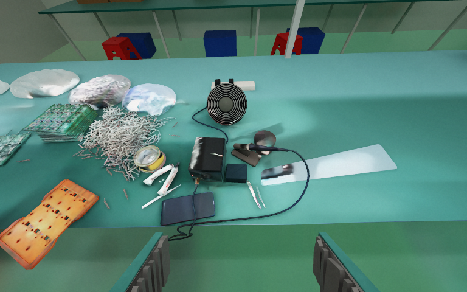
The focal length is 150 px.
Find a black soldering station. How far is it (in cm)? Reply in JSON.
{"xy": [202, 166], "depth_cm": 49.3}
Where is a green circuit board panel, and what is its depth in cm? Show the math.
Location: (84, 109)
Edge pixels: (61, 130), (87, 104)
Span in the image = √((87 − 61)² + (130 − 104)²) = 37 px
True span ≈ 17.4 cm
Distance = focal length × true span ÷ span in the image = 150 × 17.4 ÷ 37 = 70.5 cm
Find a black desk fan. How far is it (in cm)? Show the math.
Location: (224, 111)
Edge pixels: (227, 82), (227, 125)
Span in the image = 125 − 82 = 43 px
True span ≈ 18.5 cm
Distance = focal length × true span ÷ span in the image = 150 × 18.5 ÷ 43 = 64.5 cm
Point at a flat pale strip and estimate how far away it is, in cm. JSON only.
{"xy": [376, 152], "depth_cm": 61.9}
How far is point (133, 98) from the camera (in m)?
0.86
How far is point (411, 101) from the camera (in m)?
0.81
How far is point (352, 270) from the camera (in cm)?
6.2
